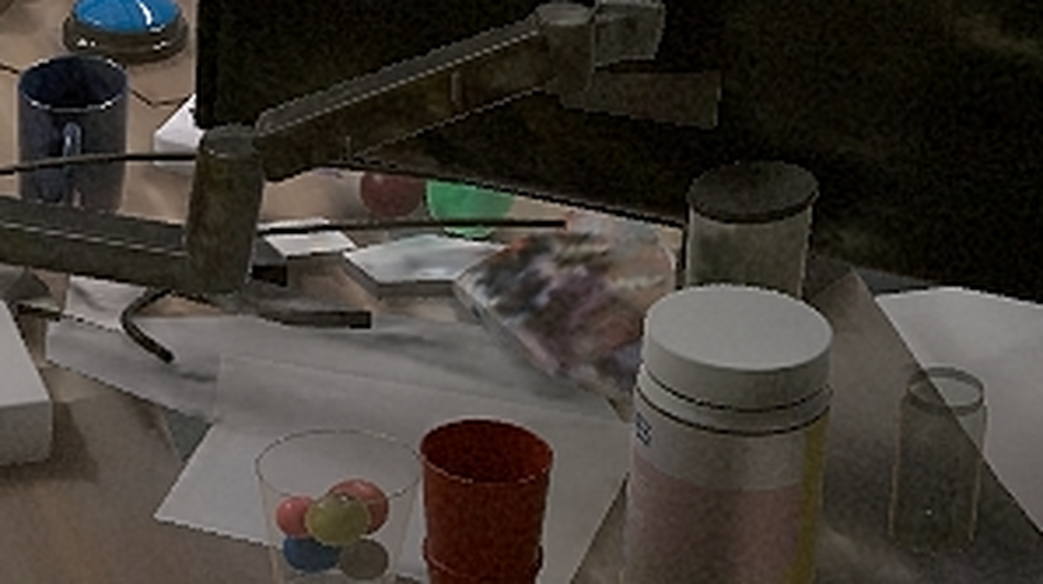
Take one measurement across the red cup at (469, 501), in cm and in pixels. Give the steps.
Real size ≈ 7.5 cm
Edges: (423, 501), (546, 501)
Size in pixels = 546 - 423 = 123 px
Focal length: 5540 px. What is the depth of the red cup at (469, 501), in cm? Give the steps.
Depth = focal length · real size / size in pixels = 5540 · 7.5 / 123 = 337.8 cm
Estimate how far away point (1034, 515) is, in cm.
384.5
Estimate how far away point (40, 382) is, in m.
3.651
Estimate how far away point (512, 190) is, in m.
3.766
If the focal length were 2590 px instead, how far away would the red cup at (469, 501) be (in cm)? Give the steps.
Depth = focal length · real size / size in pixels = 2590 · 7.5 / 123 = 157.9 cm
